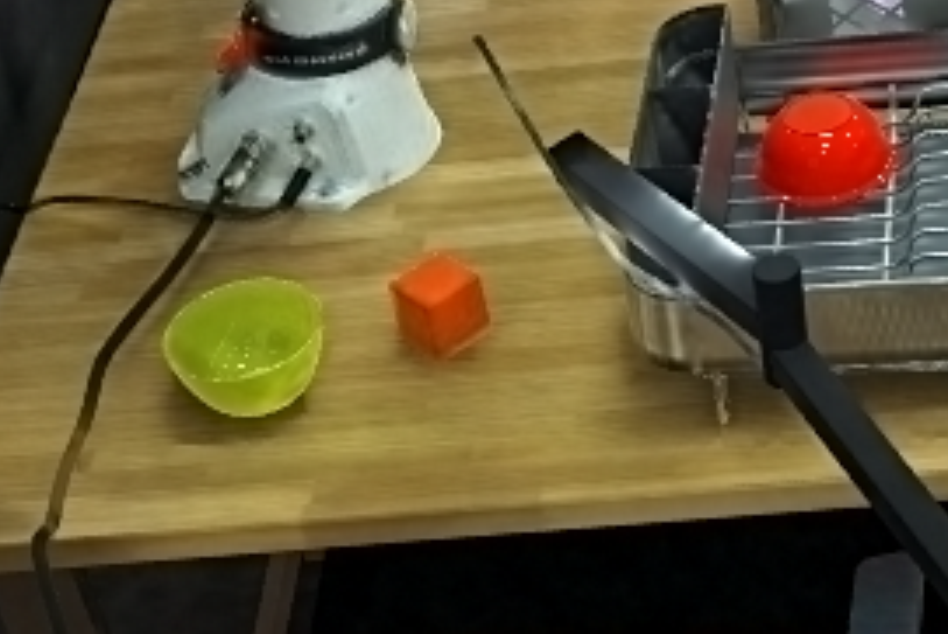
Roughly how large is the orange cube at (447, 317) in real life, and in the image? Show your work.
Real span: about 7.1 cm
Edge pixels: (416, 266), (465, 346)
Span in the image = sqrt((465 - 416)^2 + (346 - 266)^2) = 94 px
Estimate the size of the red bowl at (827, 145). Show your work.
Real span: about 10.3 cm
Edge pixels: (759, 148), (894, 148)
Span in the image = 894 - 759 = 135 px
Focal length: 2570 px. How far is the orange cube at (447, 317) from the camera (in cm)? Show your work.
Distance = focal length * real span / span in the image = 2570 * 7.1 / 94 = 194.1 cm
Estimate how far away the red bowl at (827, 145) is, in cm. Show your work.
Distance = focal length * real span / span in the image = 2570 * 10.3 / 135 = 196.1 cm
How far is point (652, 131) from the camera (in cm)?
190.8
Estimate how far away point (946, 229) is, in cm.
183.4
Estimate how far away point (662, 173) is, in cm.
181.6
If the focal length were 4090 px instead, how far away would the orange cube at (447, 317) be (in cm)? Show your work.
Distance = focal length * real span / span in the image = 4090 * 7.1 / 94 = 308.9 cm
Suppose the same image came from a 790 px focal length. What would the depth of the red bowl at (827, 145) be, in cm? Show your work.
Distance = focal length * real span / span in the image = 790 * 10.3 / 135 = 60.3 cm
